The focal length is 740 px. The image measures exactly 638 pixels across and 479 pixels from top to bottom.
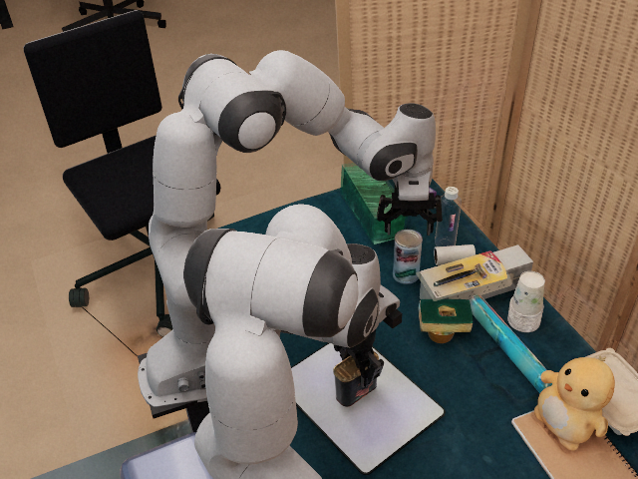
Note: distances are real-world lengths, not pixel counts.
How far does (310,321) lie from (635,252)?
1412mm

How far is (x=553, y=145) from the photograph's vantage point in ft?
6.761

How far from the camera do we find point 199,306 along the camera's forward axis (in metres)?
0.894

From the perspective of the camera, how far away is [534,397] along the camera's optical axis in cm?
155.6

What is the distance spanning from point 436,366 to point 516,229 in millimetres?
858

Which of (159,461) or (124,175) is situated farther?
(124,175)

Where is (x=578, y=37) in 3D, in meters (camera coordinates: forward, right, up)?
(1.839, 0.644, 0.501)

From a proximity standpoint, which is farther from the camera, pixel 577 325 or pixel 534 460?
pixel 577 325

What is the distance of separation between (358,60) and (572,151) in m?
0.635

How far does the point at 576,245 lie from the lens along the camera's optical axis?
215.3 centimetres

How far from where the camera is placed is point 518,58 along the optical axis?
200.6cm

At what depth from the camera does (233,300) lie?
876 mm

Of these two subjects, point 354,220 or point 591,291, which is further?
point 591,291

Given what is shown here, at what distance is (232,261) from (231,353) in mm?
107

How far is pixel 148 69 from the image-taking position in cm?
266.5

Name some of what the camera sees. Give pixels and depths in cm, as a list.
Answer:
- yellow razor package (453, 280): 169.7 cm
- office chair (113, 66): 258.0 cm
- yellow plush toy (589, 379): 137.5 cm
- paper cup (532, 284): 161.9 cm
- food can (405, 264): 177.4 cm
- blue long package (494, 323): 165.6 cm

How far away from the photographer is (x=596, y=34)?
1795 millimetres

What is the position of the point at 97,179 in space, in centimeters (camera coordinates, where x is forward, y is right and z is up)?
(265.8, -79.5, 21.6)
